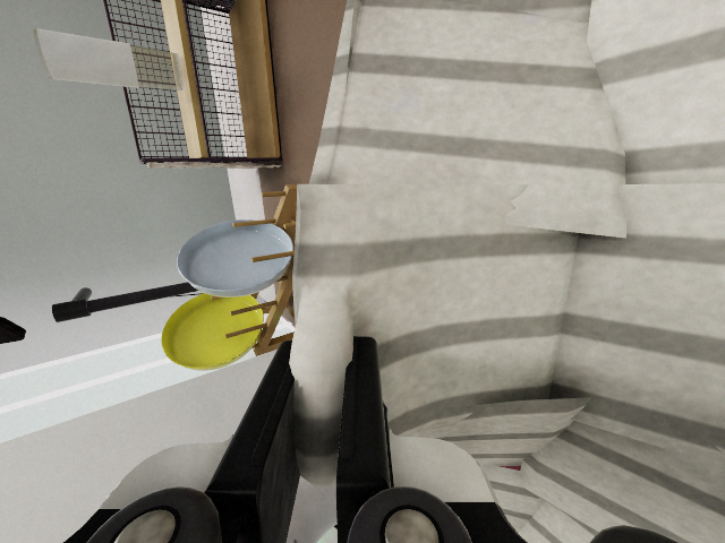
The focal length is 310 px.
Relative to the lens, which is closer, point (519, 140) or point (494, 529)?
point (494, 529)

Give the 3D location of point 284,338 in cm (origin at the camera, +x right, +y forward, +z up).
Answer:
(-16.3, 65.5, -14.2)

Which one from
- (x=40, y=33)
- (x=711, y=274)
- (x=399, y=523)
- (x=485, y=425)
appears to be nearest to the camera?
(x=399, y=523)

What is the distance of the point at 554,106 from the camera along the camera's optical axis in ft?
0.30

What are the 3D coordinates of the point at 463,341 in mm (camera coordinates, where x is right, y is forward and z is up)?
(30, 94, -21)

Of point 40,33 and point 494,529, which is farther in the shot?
point 40,33

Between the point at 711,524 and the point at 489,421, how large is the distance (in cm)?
7.1

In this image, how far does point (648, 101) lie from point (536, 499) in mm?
167

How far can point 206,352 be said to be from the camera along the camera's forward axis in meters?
0.58

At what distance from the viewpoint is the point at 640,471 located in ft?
0.34

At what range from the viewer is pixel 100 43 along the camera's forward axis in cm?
47.6

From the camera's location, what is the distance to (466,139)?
0.296 feet

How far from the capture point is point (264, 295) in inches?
36.05

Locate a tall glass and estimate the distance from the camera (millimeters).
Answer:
(139, 62), 502 millimeters

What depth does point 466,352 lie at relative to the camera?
0.10 meters

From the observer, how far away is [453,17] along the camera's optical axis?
0.325 ft

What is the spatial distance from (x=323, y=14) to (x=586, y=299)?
47.5cm

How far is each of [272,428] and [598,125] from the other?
0.366ft
